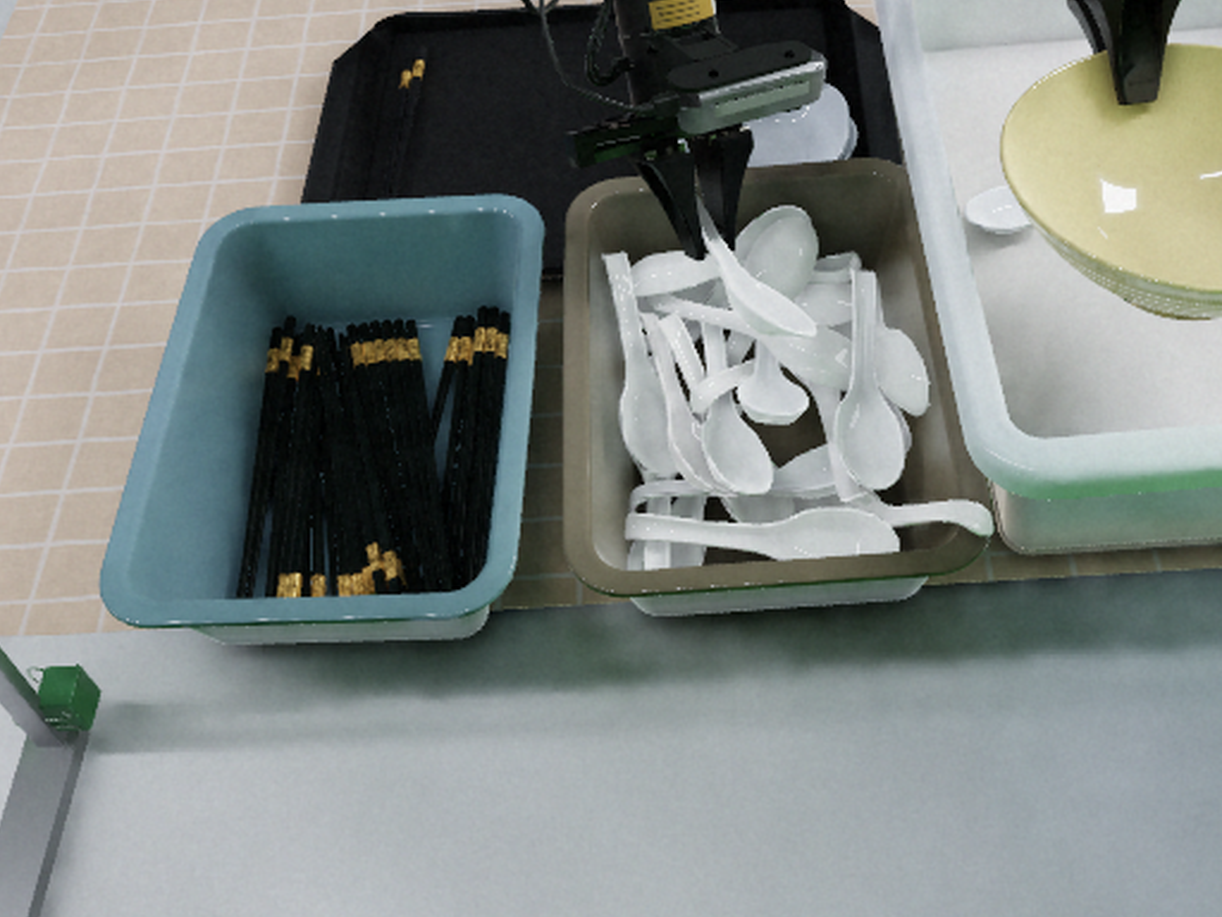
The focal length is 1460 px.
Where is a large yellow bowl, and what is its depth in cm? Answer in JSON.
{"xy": [1146, 201], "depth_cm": 87.6}
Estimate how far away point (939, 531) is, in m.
0.80
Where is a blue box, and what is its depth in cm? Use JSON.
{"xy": [168, 519], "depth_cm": 82.9}
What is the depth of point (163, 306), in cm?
102.8
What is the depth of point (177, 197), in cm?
110.0
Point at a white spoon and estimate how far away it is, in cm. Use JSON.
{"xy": [760, 311], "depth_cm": 83.5}
